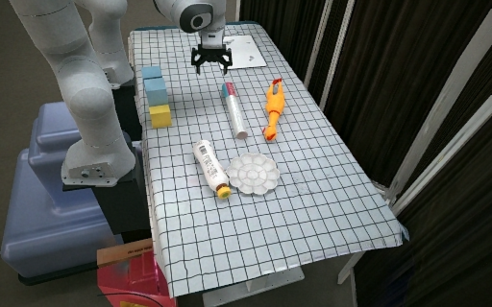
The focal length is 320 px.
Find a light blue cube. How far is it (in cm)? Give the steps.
Location: (158, 98)
Edges: (154, 78), (158, 105)
Size in the image = sqrt((158 - 154)^2 + (105 - 78)^2) = 27 px
Actual size ≈ 9.6 cm
Depth = focal length * actual size / size in the image = 320 * 9.6 / 27 = 113.8 cm
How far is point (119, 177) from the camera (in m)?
1.008
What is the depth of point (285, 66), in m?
1.523
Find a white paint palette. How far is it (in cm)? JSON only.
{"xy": [246, 173], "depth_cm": 106.8}
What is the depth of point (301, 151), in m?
1.162
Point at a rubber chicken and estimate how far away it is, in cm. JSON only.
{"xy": [278, 106], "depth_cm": 124.1}
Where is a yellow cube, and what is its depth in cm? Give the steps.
Location: (164, 118)
Edges: (158, 105), (162, 127)
Size in the image = sqrt((162 - 158)^2 + (127 - 105)^2) = 22 px
Actual size ≈ 8.1 cm
Depth = focal length * actual size / size in the image = 320 * 8.1 / 22 = 117.8 cm
